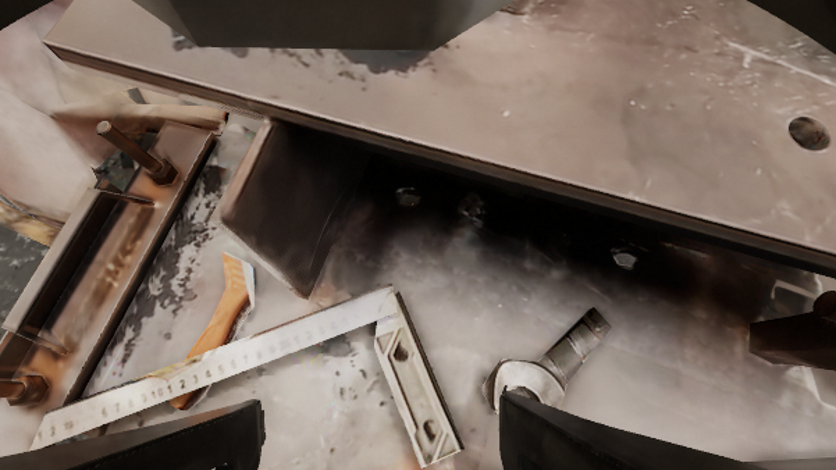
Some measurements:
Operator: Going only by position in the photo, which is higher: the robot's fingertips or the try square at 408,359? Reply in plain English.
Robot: The try square at 408,359 is higher in the photo.
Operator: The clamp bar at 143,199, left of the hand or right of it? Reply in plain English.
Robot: Left, I think.
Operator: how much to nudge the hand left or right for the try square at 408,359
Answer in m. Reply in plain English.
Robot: It comes to 0.005 meters to the right.
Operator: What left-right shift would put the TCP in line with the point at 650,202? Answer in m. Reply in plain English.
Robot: Probably 0.117 meters to the right.
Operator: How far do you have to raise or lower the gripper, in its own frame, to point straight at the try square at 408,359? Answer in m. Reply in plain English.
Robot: Go 0.069 meters down.
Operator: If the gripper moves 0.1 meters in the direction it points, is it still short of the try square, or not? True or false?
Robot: true
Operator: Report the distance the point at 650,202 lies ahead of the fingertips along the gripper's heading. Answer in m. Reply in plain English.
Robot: The point at 650,202: 0.084 meters.
